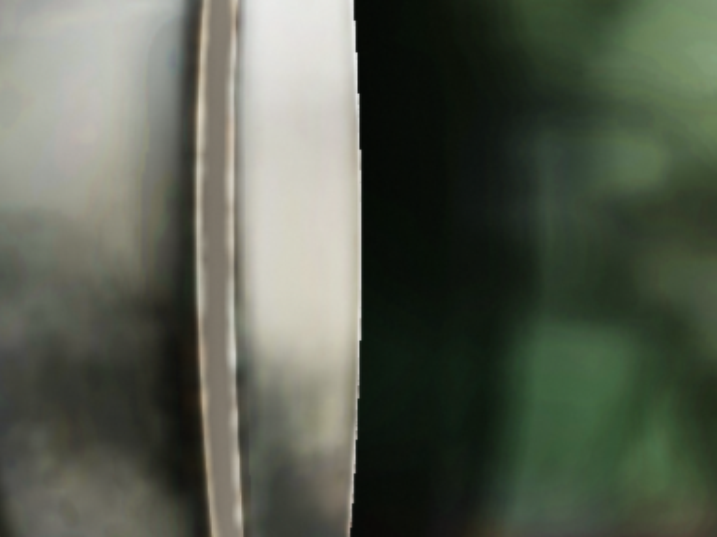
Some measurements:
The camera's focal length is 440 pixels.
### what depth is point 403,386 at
14 cm

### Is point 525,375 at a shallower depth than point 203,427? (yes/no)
no

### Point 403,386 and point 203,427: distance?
6 cm

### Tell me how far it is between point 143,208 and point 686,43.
17 cm

